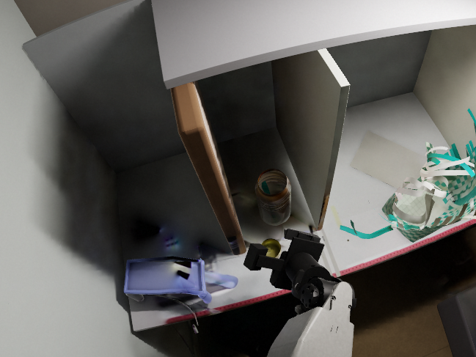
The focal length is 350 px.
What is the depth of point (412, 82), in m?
1.03
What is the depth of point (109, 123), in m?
0.90
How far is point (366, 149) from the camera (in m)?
0.99
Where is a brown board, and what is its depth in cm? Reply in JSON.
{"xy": [192, 138], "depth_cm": 46.3}
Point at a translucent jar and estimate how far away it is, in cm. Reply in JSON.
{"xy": [272, 212], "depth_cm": 84.1}
